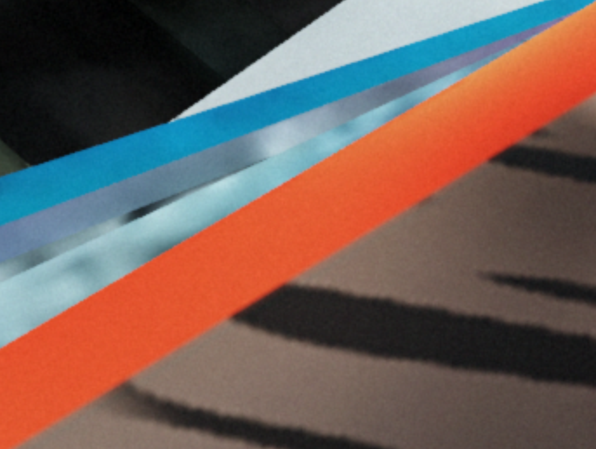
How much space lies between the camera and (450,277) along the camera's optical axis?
353mm

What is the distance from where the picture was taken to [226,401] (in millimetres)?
337

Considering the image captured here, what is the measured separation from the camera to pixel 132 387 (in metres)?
0.339

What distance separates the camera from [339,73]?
51.0cm

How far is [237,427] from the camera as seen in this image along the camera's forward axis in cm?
33.4

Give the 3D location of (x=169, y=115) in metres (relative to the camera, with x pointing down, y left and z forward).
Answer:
(-0.081, 0.095, 1.576)

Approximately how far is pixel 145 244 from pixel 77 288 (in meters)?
0.015

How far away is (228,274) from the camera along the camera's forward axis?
35.4 cm

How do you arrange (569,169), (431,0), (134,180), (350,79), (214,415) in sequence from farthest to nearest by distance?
(431,0), (350,79), (134,180), (569,169), (214,415)

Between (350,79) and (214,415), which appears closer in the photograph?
(214,415)

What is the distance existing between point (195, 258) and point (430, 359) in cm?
4.4

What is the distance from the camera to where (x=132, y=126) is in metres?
1.569

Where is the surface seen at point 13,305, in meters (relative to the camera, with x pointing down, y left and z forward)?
(0.014, 0.051, 0.380)

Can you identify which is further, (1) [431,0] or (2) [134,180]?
(1) [431,0]

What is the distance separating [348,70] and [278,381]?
0.600 feet

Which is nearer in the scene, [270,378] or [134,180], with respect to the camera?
[270,378]

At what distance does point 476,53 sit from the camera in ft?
1.580

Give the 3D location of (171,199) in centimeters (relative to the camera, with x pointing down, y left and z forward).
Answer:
(-0.5, 2.5, 41.9)

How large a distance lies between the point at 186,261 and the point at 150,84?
1.250 m

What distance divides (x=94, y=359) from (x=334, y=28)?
290 millimetres

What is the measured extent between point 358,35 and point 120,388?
0.292 metres

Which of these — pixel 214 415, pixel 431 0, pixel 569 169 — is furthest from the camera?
pixel 431 0

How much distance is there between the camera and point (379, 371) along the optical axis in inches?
13.39
